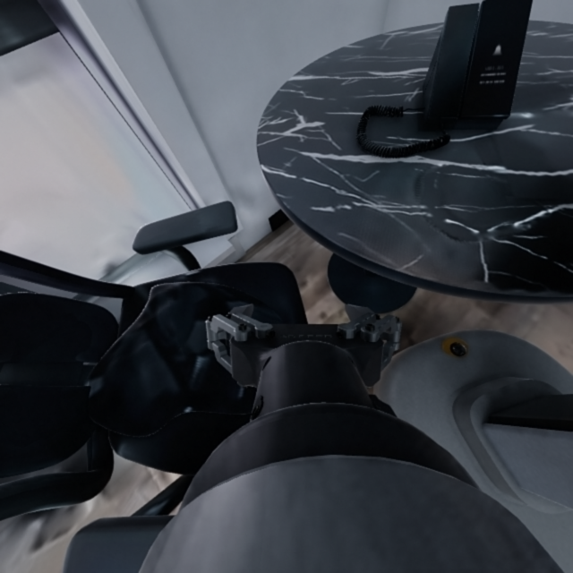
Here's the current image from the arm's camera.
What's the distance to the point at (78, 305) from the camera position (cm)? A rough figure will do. Its depth is about 47 centimetres.
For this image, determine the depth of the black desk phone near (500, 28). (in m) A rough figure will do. 0.32 metres.
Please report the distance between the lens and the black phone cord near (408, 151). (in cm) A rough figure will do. 34 centimetres, roughly.
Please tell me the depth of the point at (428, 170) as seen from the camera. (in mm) Somewhere near 328 millimetres.
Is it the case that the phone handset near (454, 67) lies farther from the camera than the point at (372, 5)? no
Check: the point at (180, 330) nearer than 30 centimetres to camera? no
